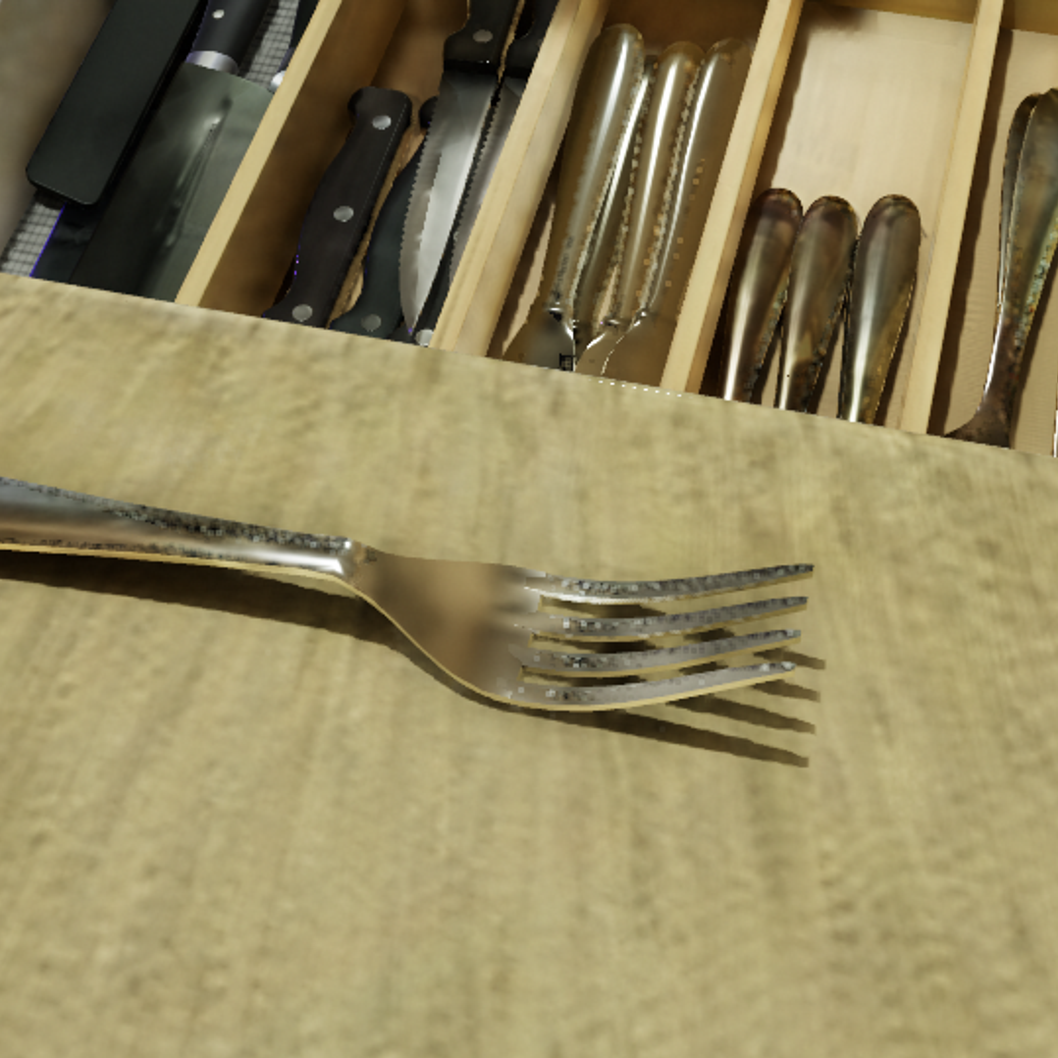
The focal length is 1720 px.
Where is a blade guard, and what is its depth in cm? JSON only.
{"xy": [69, 148], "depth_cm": 53.4}
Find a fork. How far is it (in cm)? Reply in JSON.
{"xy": [892, 254], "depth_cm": 47.4}
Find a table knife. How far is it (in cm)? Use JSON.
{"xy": [650, 142], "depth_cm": 50.7}
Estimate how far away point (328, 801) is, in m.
0.26
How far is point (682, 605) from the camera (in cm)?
27.4
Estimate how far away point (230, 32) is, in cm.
55.9
